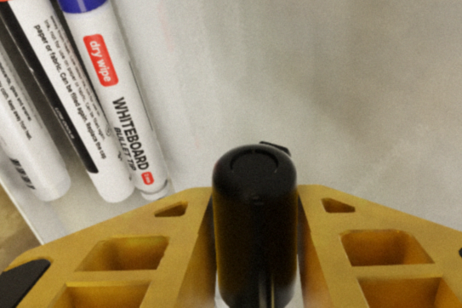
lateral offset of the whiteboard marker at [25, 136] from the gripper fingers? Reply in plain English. About 0.076 m to the left, I think.
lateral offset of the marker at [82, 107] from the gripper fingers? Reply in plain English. About 0.060 m to the left, I think.
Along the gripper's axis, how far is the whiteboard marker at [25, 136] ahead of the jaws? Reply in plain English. The whiteboard marker at [25, 136] is 0.059 m ahead.
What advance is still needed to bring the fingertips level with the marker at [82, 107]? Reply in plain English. 0.073 m ahead.
